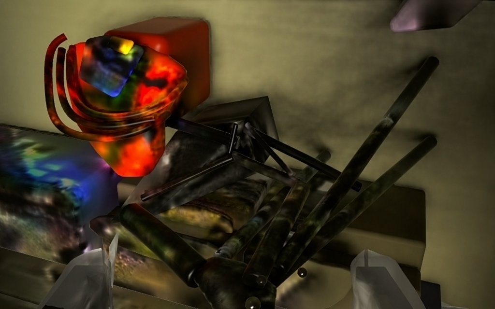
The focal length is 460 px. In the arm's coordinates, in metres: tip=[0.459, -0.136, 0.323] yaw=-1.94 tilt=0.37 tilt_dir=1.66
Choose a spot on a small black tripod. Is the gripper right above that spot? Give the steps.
Small black tripod: pixel (222, 287)
Going straight down, the gripper lands at: (353, 60)
Error right in the image ~ -0.029 m
Error up in the image ~ -0.065 m
Image right, in the arm's axes = (cos(yaw), sin(yaw)) = (cos(-1.94), sin(-1.94)) = (-0.361, -0.933)
Image up, in the arm's axes = (-sin(yaw), cos(yaw)) = (0.933, -0.361)
Move = error right * image right + error up * image up = -0.029 * (-0.361, -0.933) + (-0.065) * (0.933, -0.361) = (-0.050, 0.051) m
Target = tip + move = (0.459, -0.136) + (-0.050, 0.051) = (0.409, -0.085) m
Length of the move = sqrt((-0.050)**2 + 0.051**2) = 0.071 m
Lined up (within 0.02 m)? 0.071 >= 0.02, so no
